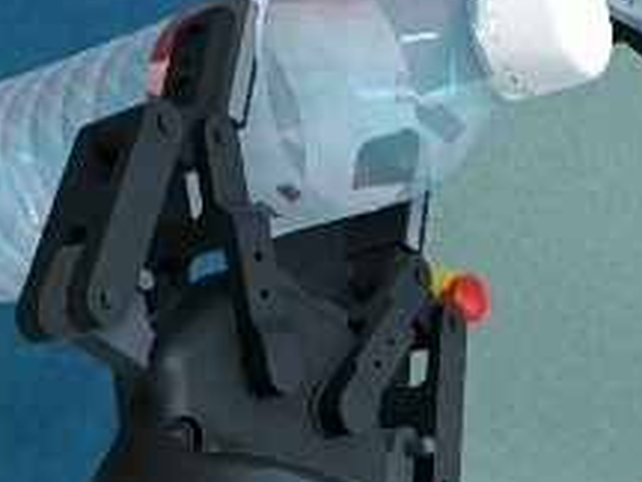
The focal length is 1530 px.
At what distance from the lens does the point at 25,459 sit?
58.7cm

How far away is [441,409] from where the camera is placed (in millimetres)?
415

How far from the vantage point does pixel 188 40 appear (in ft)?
1.28

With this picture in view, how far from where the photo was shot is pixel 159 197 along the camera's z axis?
0.35 metres

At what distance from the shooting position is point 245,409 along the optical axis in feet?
1.17
